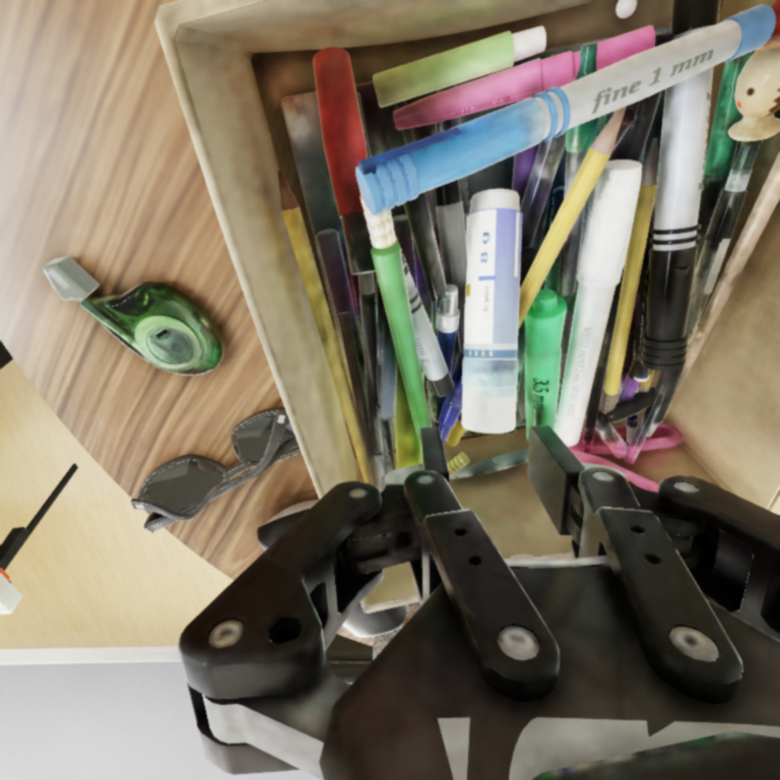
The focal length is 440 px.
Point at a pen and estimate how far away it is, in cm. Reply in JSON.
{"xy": [713, 263], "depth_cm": 18.9}
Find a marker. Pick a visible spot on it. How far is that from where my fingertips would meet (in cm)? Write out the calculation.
Where the fingertips would meet: at (482, 450), depth ≈ 16.7 cm
Marker: at (654, 70), depth ≈ 12.5 cm
Forward = object depth − fingertip depth = 12.5 − 16.7 = -4.2 cm
Right of the fingertips ≈ 4.0 cm
Down from the fingertips ≈ -11.3 cm
Straight-line distance = √(forward² + right² + down²) = √((-4.2)² + 4.0² + (-11.3)²) = 12.7 cm
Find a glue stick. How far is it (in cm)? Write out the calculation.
Position in the image: (493, 276)
Opposite edges: (488, 433), (495, 189)
Size in the image = √((495 − 488)² + (433 − 189)²) = 244 px
Actual size ≈ 9.7 cm
Depth = focal length × actual size / size in the image = 440 × 9.7 / 244 = 17.5 cm
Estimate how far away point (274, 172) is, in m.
0.18
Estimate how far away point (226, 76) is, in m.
0.13
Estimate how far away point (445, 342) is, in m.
0.19
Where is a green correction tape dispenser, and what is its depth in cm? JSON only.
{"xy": [179, 336], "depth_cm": 22.9}
